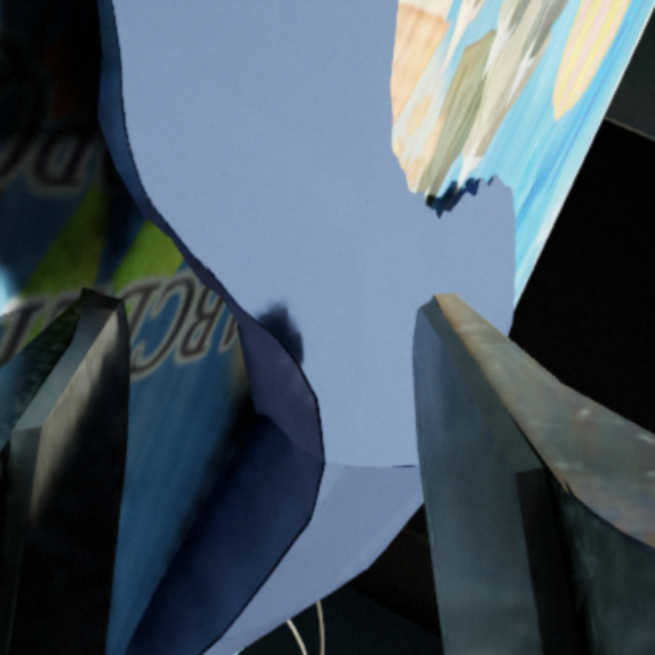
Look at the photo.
> Please estimate how far the point at (538, 347) lies from the point at (299, 135). (Unit: millimetres)
1306
> Give me the range from the camera to the blue-grey cloth at (227, 47). (Unit: millimetres)
131
> Looking at this photo, would you say the point at (251, 42) is nearer to the camera than the point at (164, 538)? True or false?
True.
> Please tell me the depth of the point at (588, 292) as seen from the camera. (Unit: millimetres)
1465
> How far into the scene is the point at (553, 570), counting from the camera, in millimetres?
90
> What's the distance from my viewpoint to the point at (450, 517), in millimetres?
128
